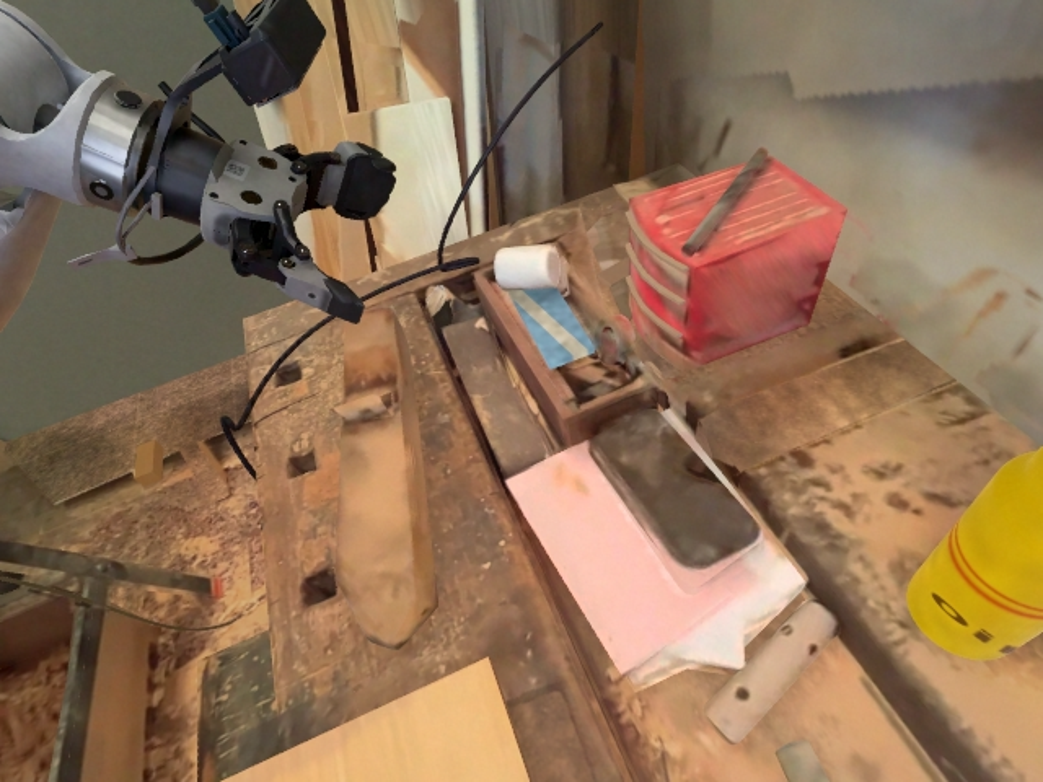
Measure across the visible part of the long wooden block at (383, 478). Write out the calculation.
Actual size ≈ 7.8 cm
Endpoints: (339, 483), (423, 474)
Size in pixels = √((423 − 339)² + (483 − 474)²) = 84 px
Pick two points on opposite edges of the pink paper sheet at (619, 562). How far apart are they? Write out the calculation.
Actual size ≈ 19.8 cm
Endpoints: (541, 461), (677, 636)
Size in pixels = √((677 − 541)² + (636 − 461)²) = 222 px
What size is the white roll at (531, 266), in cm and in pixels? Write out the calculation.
Actual size ≈ 8.3 cm
Endpoints: (494, 270), (560, 264)
Size in pixels = √((560 − 494)² + (270 − 264)²) = 66 px
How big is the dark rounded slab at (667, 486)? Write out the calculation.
Actual size ≈ 17.4 cm
Endpoints: (621, 422), (729, 570)
Size in pixels = √((729 − 621)² + (570 − 422)²) = 183 px
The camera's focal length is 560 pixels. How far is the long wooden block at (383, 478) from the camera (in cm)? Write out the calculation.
Depth = focal length × actual size / size in pixels = 560 × 7.8 / 84 = 52.0 cm
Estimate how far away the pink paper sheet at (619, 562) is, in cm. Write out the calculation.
Depth = focal length × actual size / size in pixels = 560 × 19.8 / 222 = 49.9 cm
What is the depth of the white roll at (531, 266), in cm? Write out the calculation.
Depth = focal length × actual size / size in pixels = 560 × 8.3 / 66 = 70.4 cm
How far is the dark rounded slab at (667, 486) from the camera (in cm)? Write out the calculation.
Depth = focal length × actual size / size in pixels = 560 × 17.4 / 183 = 53.2 cm
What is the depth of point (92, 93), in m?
0.32
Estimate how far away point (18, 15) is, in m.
0.33
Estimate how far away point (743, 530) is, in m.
0.48
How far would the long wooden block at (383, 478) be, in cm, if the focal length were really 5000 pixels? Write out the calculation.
Depth = focal length × actual size / size in pixels = 5000 × 7.8 / 84 = 464.3 cm
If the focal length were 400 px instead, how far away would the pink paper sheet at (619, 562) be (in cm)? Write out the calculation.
Depth = focal length × actual size / size in pixels = 400 × 19.8 / 222 = 35.7 cm
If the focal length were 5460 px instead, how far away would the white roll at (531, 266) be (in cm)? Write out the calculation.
Depth = focal length × actual size / size in pixels = 5460 × 8.3 / 66 = 686.6 cm
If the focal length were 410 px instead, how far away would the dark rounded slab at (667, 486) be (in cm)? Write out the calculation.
Depth = focal length × actual size / size in pixels = 410 × 17.4 / 183 = 39.0 cm
